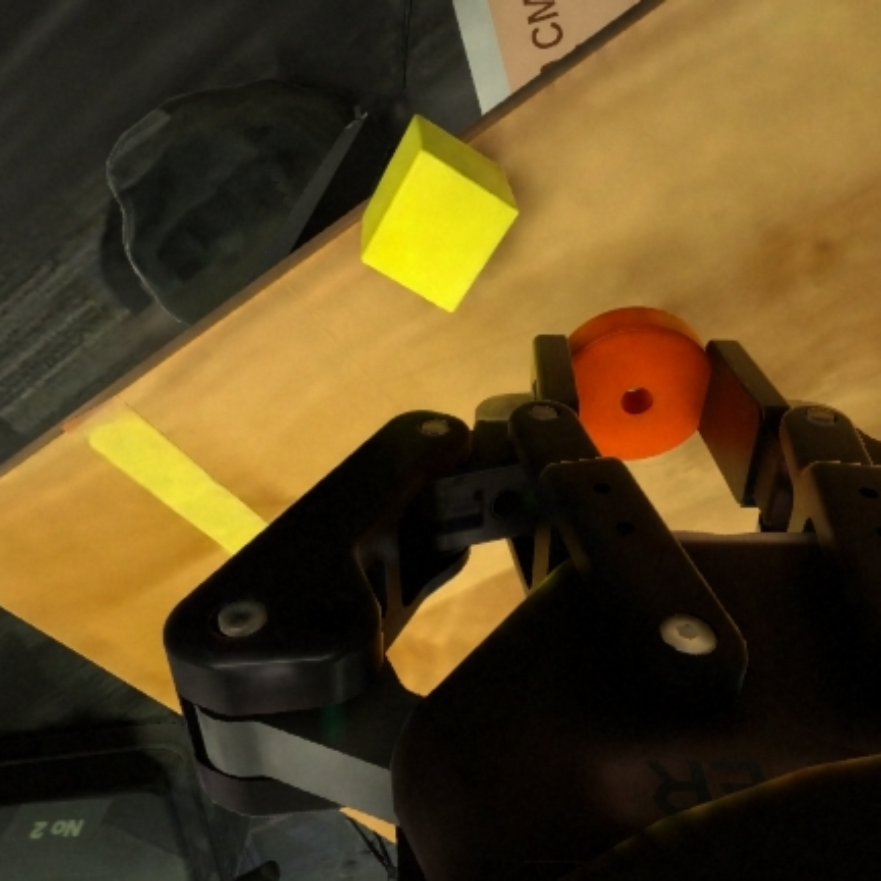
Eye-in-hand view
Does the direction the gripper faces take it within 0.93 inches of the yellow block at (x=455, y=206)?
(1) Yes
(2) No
(2)
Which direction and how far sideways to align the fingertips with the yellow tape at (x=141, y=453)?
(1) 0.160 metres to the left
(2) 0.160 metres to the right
(1)
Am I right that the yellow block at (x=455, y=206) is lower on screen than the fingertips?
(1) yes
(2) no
(2)
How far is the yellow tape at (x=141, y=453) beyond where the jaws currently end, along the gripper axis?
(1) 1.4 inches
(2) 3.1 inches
(2)
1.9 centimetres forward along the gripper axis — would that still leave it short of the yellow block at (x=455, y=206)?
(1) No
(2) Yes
(2)
